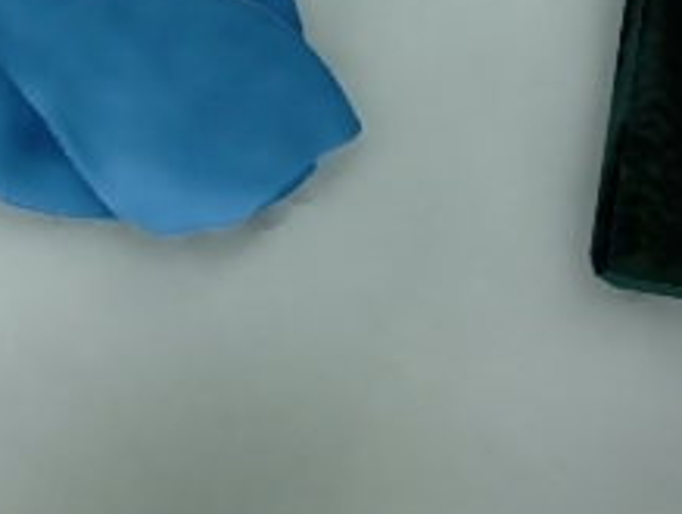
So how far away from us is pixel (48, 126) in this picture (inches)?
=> 13.2
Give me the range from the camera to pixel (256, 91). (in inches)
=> 13.2
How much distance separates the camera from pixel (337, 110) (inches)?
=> 13.2
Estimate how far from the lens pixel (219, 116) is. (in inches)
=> 13.1
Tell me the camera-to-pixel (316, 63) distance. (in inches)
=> 13.4
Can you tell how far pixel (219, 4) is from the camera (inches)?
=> 13.4
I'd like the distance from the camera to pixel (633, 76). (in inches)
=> 14.2
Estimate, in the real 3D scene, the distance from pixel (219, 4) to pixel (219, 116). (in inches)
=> 1.2
